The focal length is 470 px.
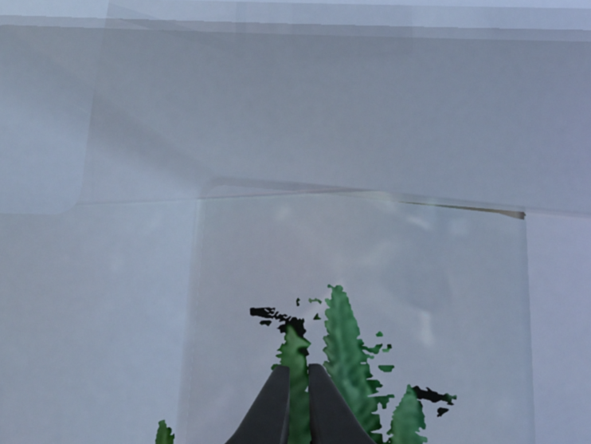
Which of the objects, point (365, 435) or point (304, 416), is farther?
point (304, 416)

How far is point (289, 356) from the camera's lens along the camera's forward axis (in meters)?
0.107

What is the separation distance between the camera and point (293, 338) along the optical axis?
109mm

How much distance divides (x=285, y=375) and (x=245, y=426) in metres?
0.024

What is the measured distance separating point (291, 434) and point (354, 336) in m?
0.046

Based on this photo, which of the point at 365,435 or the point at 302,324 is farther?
the point at 302,324

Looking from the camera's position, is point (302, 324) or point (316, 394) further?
point (302, 324)

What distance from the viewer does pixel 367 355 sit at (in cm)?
13.5

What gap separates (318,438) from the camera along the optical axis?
76mm

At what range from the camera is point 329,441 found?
72 mm

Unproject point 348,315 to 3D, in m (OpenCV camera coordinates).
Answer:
(0.016, 0.028, 0.139)

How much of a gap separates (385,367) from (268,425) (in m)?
0.065

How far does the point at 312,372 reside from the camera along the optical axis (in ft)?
0.331

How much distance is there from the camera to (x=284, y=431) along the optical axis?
0.269ft

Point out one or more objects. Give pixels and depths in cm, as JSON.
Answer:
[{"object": "green branch", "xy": [162, 433], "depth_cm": 15.1}]

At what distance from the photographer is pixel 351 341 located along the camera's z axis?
0.137 meters

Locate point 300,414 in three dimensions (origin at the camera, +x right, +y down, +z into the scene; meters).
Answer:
(0.001, 0.041, 0.098)
